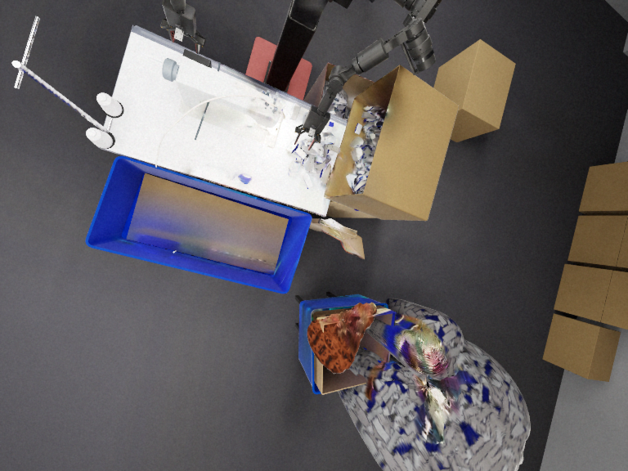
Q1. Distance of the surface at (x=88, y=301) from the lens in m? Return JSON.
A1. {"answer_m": 1.84}

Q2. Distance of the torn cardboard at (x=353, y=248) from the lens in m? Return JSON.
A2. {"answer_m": 1.68}

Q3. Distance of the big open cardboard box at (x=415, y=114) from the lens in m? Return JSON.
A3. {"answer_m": 1.24}

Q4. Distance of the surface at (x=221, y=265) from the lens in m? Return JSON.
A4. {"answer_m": 1.69}

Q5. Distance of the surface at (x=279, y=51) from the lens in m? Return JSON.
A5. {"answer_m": 1.68}

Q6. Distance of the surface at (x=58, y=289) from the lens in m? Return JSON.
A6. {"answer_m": 1.78}

